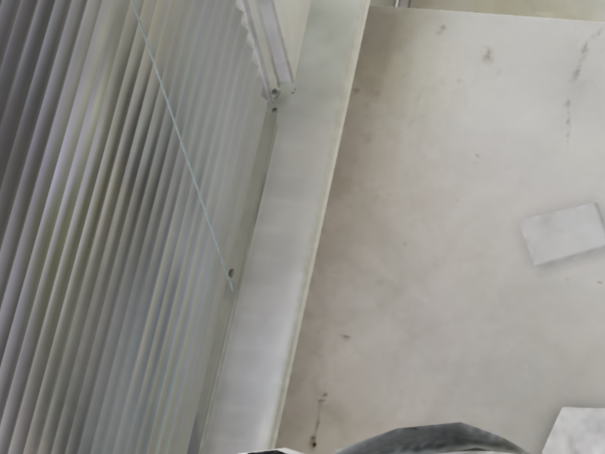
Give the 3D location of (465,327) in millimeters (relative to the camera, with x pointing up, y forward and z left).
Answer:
(-63, 1545, -102)

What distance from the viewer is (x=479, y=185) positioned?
1597 mm

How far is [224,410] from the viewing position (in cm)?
145.7

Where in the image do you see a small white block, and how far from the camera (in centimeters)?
(556, 239), 156.5 centimeters

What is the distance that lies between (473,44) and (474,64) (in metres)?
0.02

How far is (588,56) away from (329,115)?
196mm

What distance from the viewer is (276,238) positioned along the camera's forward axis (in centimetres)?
151.2

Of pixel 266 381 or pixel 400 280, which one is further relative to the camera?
pixel 400 280

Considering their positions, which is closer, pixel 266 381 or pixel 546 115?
pixel 266 381

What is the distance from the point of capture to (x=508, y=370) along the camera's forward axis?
152.6 centimetres

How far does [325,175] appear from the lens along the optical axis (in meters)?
1.53

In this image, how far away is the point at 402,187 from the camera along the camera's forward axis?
160.5 cm

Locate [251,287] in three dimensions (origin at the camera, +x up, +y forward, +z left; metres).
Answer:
(-0.037, 1.497, 0.031)

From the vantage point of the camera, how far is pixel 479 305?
155.2 cm

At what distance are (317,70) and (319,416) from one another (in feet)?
0.72

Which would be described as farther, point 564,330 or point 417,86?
point 417,86

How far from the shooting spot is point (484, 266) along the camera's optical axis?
156.6cm

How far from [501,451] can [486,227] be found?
1.692ft
